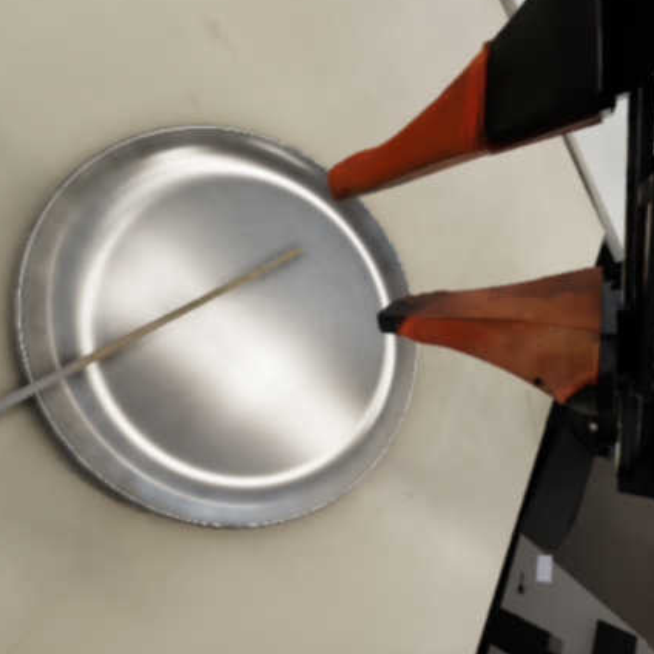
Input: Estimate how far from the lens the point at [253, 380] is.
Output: 24.8 centimetres
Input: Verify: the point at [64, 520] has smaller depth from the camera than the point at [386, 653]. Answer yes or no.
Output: Yes
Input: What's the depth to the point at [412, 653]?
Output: 27.3 centimetres
